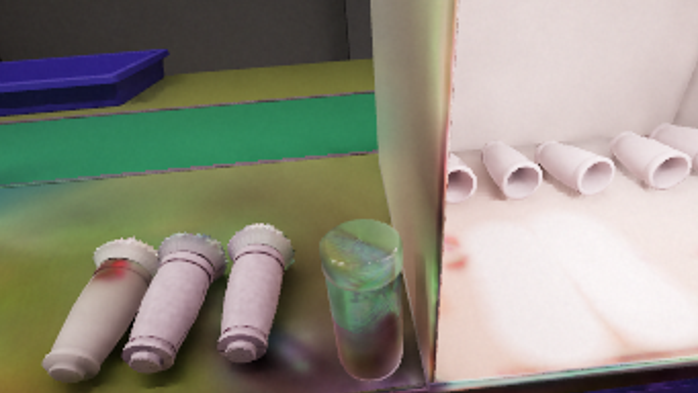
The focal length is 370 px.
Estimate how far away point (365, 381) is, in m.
0.287
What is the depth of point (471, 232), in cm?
41.5
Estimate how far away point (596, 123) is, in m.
0.590
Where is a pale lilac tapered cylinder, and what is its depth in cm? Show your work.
Location: (179, 281)
Edges: (137, 372), (196, 255)
Apparent span = sqrt((196 - 137)**2 + (372 - 255)**2) = 131 px
Actual span ~ 10.7 cm
Depth = focal length * actual span / apparent span = 370 * 10.7 / 131 = 30.2 cm
